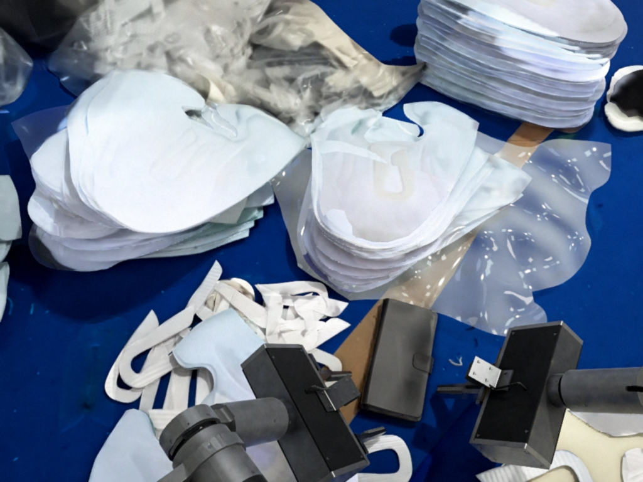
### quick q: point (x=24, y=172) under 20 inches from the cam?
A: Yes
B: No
B

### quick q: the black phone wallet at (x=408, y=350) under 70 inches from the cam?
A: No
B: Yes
B

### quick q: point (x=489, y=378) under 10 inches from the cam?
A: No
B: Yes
A

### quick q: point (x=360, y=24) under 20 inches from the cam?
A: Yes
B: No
B

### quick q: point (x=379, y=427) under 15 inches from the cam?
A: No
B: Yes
A

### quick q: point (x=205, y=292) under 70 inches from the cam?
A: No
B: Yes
B

